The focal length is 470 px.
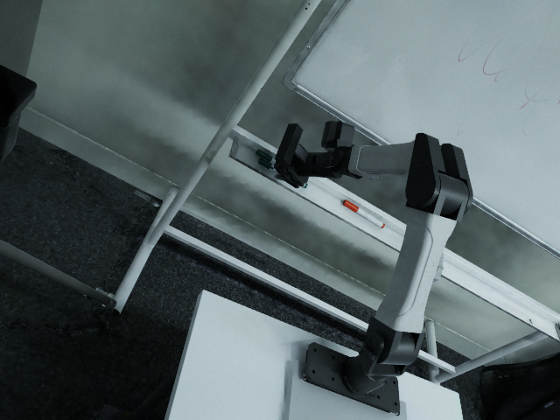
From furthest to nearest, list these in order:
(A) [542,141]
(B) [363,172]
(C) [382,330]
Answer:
(A) [542,141] > (B) [363,172] > (C) [382,330]

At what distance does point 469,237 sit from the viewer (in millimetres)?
1719

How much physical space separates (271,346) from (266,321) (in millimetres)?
48

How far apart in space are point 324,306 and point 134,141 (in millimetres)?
887

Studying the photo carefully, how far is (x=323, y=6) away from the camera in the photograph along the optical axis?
1227 mm

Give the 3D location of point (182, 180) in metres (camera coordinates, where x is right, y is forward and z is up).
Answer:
(-0.363, 1.736, 0.109)

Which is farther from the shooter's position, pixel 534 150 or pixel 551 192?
pixel 551 192

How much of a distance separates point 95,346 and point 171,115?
75.6cm

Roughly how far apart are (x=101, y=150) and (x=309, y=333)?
3.791 ft

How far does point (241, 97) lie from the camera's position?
3.632 ft

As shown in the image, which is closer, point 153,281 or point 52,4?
point 52,4

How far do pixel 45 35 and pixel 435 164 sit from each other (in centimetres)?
125.0

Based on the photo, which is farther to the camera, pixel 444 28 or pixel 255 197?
pixel 255 197

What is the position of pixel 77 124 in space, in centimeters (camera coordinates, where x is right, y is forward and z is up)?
(-70.6, 162.6, 29.7)

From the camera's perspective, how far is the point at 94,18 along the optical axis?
4.416ft

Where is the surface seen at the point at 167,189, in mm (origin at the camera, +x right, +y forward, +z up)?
(-427, 1772, 78)

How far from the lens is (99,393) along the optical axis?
1.305m

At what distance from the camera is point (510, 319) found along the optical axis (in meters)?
2.017

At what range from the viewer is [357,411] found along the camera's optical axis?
821 millimetres

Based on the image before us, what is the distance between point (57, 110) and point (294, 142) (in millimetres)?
1006

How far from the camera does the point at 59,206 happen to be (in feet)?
5.157

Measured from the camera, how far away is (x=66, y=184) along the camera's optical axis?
1.633 meters

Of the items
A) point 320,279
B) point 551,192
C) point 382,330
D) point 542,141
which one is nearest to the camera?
point 382,330
